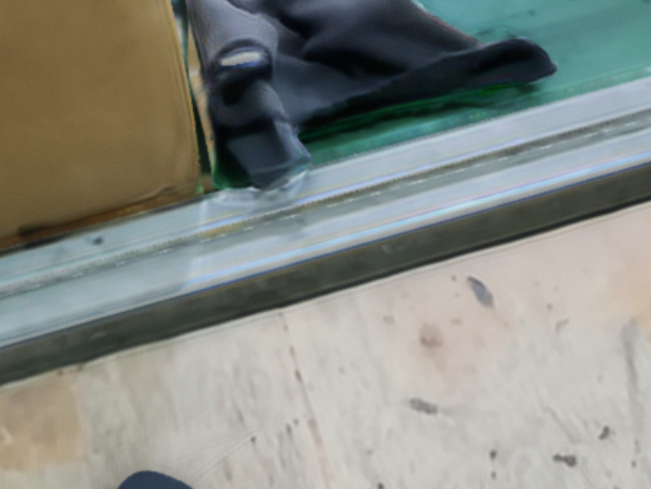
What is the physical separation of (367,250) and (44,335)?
0.143 metres

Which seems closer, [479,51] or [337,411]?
[337,411]

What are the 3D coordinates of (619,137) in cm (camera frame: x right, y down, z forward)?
(13.2, -4.8, 38.1)

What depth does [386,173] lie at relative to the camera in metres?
0.370

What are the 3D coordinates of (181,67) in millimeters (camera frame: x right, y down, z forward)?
(-53, -65, 302)

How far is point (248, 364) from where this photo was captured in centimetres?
34.8

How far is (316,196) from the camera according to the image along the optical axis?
364 millimetres

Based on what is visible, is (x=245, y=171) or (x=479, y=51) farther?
(x=479, y=51)

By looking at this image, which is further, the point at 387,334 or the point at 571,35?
the point at 571,35

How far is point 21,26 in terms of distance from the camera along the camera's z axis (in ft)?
0.834

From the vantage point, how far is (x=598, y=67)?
1.401ft

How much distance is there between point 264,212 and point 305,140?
0.197ft

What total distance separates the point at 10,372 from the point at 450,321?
186mm

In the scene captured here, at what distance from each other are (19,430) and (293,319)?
12.0 centimetres

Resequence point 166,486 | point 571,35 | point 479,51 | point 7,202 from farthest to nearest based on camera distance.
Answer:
point 571,35, point 479,51, point 7,202, point 166,486

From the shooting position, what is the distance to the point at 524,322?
14.16 inches

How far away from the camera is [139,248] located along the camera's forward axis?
1.159 ft

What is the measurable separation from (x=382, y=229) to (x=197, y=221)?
79 mm

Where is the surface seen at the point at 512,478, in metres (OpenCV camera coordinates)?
(0.073, 0.091, 0.332)

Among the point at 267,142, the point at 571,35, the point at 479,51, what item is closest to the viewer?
the point at 267,142

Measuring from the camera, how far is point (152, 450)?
13.10 inches

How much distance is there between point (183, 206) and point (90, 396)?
0.290ft

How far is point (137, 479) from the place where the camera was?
1.007ft
